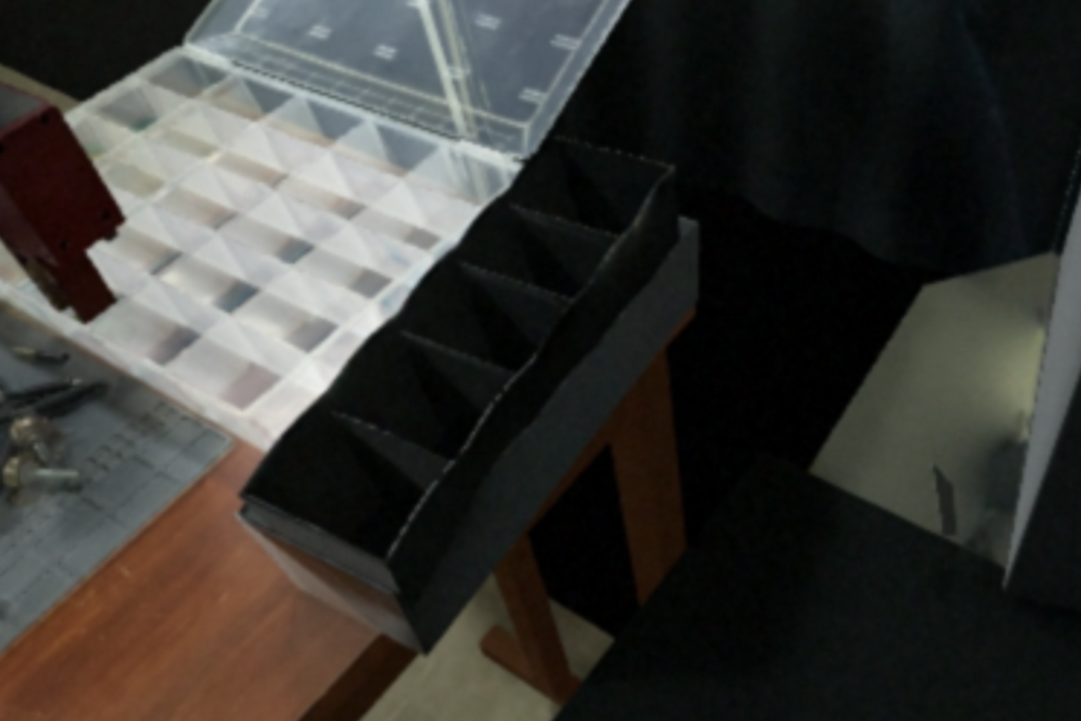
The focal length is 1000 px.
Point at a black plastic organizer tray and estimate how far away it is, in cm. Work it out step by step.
Location: (610, 264)
Edge pixels: (316, 596), (646, 159)
Apparent size = √((646 - 316)² + (596 - 159)²) = 548 px
Actual size ≈ 28.8 cm
Distance = focal length · actual size / apparent size = 1000 · 28.8 / 548 = 52.6 cm
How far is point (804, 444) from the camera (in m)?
0.95
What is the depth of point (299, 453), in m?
0.45
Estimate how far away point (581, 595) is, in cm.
127.3
